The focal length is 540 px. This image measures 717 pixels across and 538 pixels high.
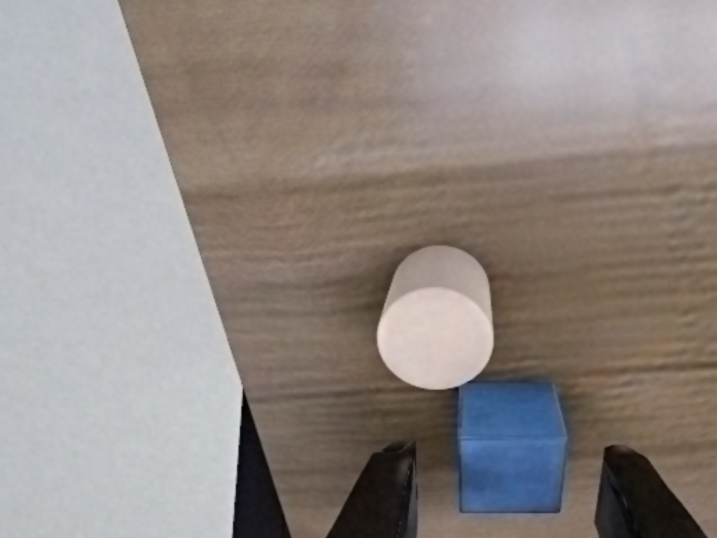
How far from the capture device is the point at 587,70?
0.422 feet

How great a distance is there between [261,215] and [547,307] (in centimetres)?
8.6

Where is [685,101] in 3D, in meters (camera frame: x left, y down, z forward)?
(-0.082, -0.042, 0.126)

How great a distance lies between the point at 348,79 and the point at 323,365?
0.084 m

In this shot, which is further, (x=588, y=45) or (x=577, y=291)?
(x=577, y=291)

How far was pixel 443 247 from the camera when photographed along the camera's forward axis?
150mm

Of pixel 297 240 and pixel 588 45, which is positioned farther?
pixel 297 240

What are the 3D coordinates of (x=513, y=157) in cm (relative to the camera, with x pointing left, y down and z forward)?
(-4.1, -2.9, 14.0)

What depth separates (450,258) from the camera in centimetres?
14.3

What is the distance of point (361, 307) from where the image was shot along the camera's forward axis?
0.164 m

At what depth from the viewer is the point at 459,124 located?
140 mm

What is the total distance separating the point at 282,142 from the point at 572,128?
75 millimetres

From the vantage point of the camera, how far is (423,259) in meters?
0.144

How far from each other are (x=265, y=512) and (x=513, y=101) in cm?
16.8

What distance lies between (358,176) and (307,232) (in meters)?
0.022

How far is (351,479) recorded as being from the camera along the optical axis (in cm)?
19.1

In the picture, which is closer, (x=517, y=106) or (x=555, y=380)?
(x=517, y=106)

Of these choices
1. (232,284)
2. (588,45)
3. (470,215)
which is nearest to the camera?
(588,45)

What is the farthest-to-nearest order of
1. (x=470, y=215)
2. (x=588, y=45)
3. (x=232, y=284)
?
(x=232, y=284) → (x=470, y=215) → (x=588, y=45)

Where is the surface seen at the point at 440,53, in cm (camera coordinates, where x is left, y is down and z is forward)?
(-2.1, -5.2, 13.5)

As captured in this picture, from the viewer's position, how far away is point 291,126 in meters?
0.149

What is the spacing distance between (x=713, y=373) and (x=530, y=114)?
0.327ft

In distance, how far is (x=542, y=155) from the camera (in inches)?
5.43
